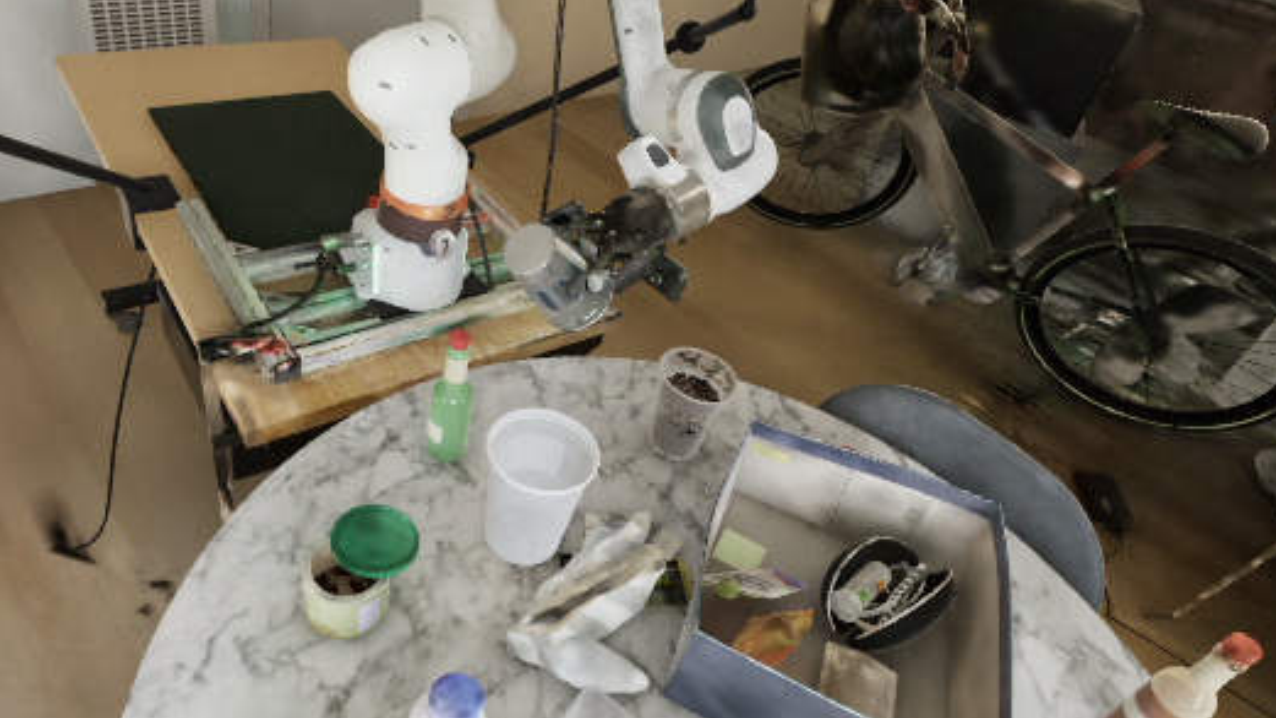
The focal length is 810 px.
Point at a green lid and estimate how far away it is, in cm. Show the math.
Location: (385, 535)
Endpoints: (330, 541), (418, 541)
Span in pixels = 418 − 330 = 88 px
Real span ≈ 8.3 cm
Distance from the camera = focal length × real span / span in pixels = 810 × 8.3 / 88 = 76.4 cm
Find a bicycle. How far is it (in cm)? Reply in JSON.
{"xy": [843, 30], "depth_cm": 221.7}
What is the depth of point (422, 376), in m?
1.118
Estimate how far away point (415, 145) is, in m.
1.000
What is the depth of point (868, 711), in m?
0.765
